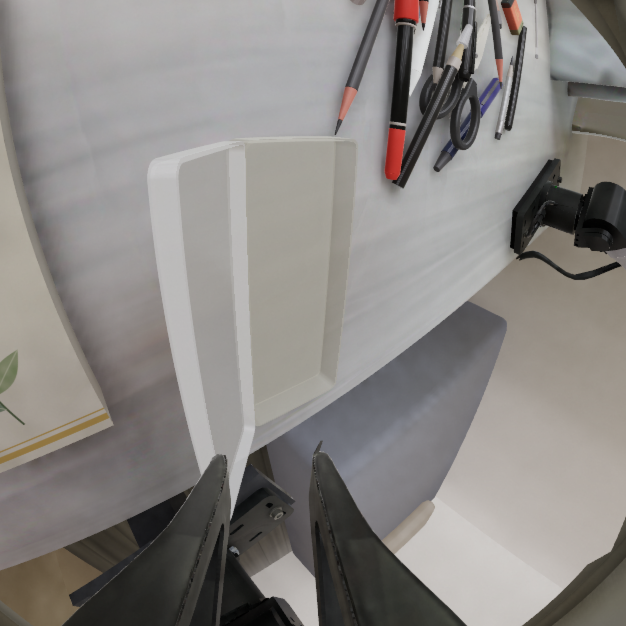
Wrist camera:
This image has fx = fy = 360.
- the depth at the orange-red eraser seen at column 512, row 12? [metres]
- About 0.231 meters.
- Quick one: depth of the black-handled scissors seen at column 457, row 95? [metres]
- About 0.214 meters.
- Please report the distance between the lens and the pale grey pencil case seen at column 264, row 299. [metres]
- About 0.196 meters.
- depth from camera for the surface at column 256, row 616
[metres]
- About 0.205 meters.
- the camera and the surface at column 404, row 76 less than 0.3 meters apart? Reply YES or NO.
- YES.
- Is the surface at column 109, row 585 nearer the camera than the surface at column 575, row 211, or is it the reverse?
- The surface at column 109, row 585.
